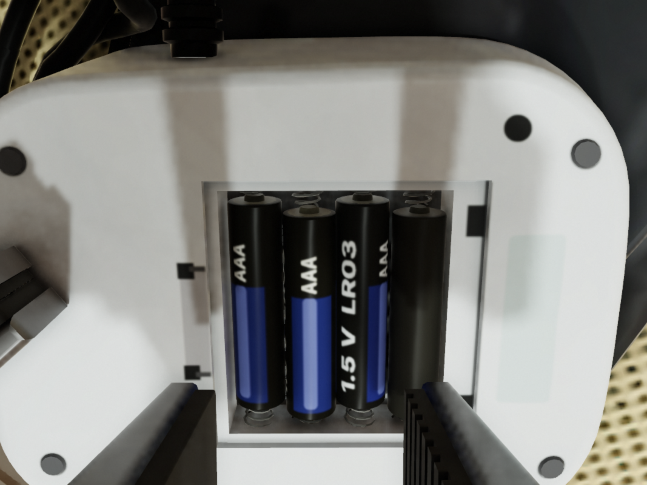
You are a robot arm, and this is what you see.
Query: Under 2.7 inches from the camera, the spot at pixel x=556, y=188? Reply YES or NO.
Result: NO
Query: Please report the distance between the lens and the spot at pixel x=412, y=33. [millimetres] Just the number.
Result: 131
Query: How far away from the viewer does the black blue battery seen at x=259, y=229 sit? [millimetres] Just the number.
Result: 113
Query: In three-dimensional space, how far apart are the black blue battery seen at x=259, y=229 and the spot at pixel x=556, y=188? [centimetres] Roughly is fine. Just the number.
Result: 5
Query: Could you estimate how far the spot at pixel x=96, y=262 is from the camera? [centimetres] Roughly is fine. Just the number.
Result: 11
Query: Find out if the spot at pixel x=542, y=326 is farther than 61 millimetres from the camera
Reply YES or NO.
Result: YES
